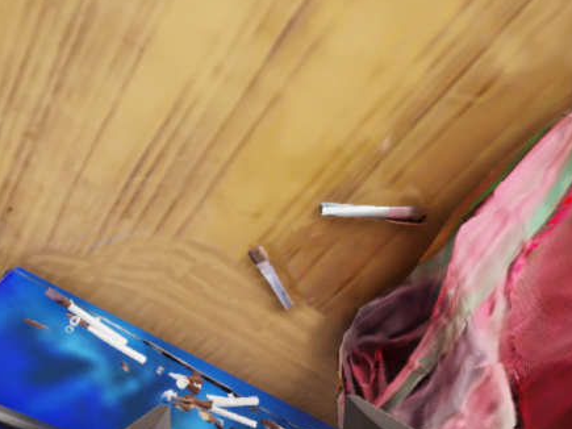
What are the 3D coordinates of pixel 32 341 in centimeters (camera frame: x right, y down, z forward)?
(-9.2, 4.6, 14.3)

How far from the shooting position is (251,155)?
0.148 metres

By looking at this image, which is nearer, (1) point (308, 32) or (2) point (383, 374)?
(1) point (308, 32)

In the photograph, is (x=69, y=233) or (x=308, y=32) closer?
(x=308, y=32)

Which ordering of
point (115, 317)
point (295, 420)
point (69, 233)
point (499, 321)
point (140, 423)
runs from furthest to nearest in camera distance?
point (295, 420) → point (115, 317) → point (69, 233) → point (499, 321) → point (140, 423)

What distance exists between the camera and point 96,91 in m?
0.131

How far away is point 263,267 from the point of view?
0.171 m

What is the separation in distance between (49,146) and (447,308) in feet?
0.489

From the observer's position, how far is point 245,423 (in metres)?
0.186

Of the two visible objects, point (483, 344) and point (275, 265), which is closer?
point (483, 344)

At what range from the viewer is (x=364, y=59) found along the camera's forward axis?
0.134 metres

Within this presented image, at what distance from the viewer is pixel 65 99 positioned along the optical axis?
5.16 inches

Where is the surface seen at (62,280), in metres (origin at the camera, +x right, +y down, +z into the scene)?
(-0.097, 0.029, 0.171)

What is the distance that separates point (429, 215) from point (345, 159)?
4.3 centimetres

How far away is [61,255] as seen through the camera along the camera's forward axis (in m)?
0.164

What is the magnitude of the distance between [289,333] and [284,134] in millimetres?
100

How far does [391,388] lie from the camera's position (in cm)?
15.2

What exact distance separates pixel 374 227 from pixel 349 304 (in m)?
0.042

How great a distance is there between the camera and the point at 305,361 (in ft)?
0.689

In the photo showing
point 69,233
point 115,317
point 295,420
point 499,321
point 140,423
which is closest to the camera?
point 140,423

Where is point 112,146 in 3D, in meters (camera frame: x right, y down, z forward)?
(-0.061, -0.024, 0.141)

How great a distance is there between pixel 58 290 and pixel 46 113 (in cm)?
7.8

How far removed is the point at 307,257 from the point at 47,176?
105 mm
